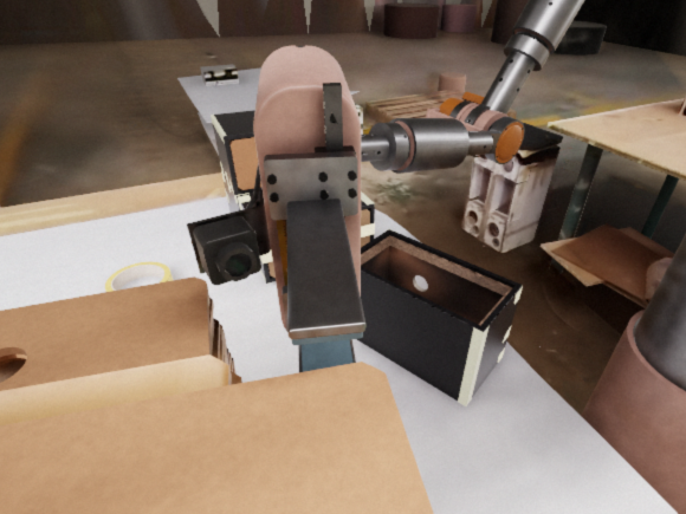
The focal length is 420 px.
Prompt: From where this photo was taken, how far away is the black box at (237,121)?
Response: 791 millimetres.

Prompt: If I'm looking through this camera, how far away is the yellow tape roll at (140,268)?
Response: 759 millimetres.

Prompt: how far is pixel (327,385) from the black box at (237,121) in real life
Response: 736 millimetres.

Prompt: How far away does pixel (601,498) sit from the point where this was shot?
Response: 419 millimetres.

